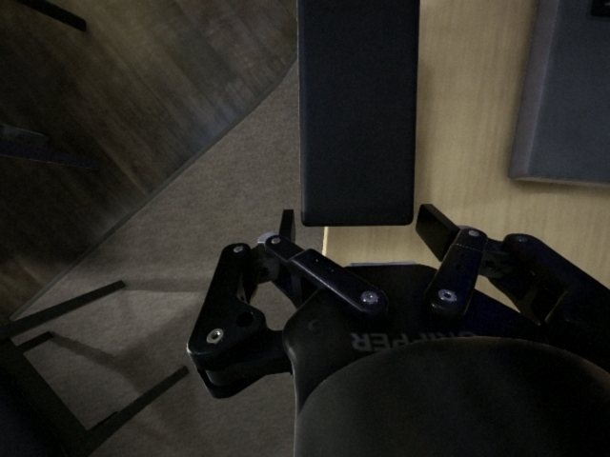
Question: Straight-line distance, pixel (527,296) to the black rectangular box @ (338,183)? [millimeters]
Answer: Around 106 mm.

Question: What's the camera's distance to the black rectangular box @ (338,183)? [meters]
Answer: Approximately 0.143 m.

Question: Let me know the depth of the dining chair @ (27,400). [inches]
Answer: Estimated at 21.2 in.

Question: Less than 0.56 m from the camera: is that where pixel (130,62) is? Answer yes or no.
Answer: No.

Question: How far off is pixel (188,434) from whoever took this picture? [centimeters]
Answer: It's 103.0 cm away.

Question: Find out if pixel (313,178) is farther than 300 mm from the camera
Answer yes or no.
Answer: No.

